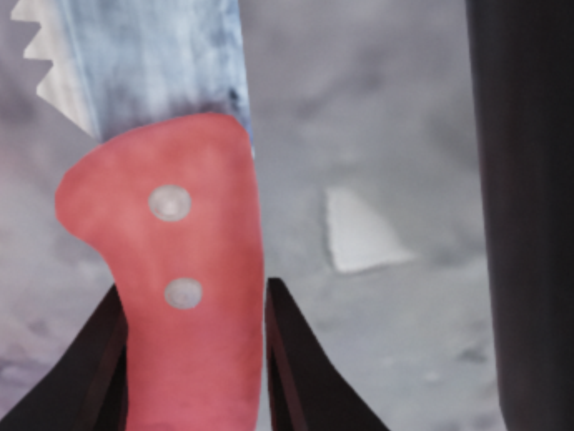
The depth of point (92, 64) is 3.5 in.
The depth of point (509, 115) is 3.7 in.
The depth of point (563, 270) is 3.7 in.
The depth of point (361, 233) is 7.8 in.
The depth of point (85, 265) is 7.6 in.
